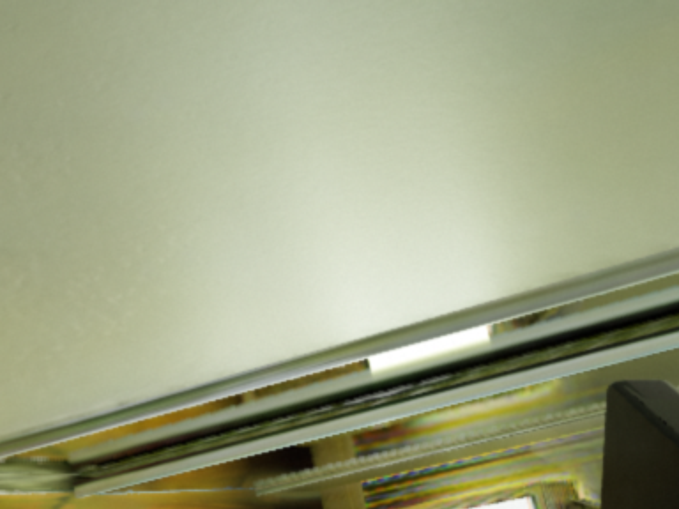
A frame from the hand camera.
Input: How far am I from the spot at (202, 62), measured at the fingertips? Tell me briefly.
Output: The spot at (202, 62) is located 0.386 meters from the end effector's fingertips.
